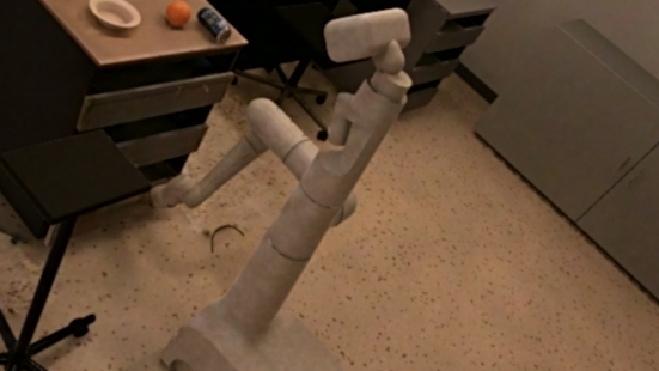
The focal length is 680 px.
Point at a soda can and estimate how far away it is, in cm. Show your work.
Location: (221, 28)
Endpoints: (199, 10), (228, 38)
Size in the image = √((228 - 199)² + (38 - 10)²) = 40 px
True size ≈ 13.0 cm
Distance from the camera = focal length · true size / size in the image = 680 · 13.0 / 40 = 221.0 cm
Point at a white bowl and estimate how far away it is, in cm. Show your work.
Location: (114, 8)
Endpoints: (89, 0), (137, 24)
Size in the image = √((137 - 89)² + (24 - 0)²) = 54 px
True size ≈ 15.0 cm
Distance from the camera = focal length · true size / size in the image = 680 · 15.0 / 54 = 188.9 cm
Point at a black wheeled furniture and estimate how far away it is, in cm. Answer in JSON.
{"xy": [59, 175], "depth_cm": 131.4}
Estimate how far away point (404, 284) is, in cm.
319.8
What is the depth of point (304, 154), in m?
2.102
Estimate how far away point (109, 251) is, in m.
2.528
